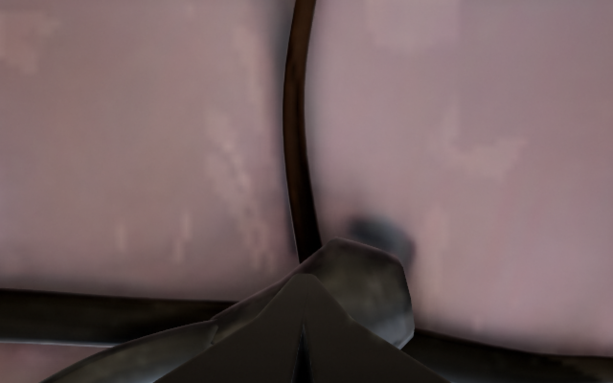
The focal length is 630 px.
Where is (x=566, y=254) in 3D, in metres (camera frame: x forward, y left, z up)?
(0.182, -0.075, -0.018)

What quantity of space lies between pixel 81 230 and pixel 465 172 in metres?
0.107

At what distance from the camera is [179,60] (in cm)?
17.9

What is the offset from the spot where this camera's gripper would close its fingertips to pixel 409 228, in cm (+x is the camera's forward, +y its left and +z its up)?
(5.2, -3.0, 1.2)

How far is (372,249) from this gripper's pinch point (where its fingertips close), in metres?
0.050

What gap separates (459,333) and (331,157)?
64 millimetres

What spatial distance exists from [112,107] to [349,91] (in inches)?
2.60

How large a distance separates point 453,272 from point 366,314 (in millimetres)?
31

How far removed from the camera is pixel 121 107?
0.177m

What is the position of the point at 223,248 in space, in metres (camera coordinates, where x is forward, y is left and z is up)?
(0.182, 0.024, -0.016)

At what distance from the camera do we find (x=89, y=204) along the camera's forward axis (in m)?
0.174

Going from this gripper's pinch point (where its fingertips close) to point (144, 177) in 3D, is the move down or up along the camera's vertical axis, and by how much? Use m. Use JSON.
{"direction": "up", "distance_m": 0.026}

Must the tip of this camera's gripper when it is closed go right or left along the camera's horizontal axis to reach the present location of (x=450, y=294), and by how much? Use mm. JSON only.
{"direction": "right", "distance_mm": 42}

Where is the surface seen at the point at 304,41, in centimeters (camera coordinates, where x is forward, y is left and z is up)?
(17.3, 0.1, 4.1)

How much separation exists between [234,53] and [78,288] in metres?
0.078

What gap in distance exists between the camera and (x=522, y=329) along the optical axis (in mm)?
187

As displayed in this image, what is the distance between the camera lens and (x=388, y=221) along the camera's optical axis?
182 millimetres

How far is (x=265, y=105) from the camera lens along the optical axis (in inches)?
7.15

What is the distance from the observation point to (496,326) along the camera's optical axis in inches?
7.32

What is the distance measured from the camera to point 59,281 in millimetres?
173

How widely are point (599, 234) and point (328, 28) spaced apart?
9.6 cm

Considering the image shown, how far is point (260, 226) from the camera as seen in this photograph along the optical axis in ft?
0.606
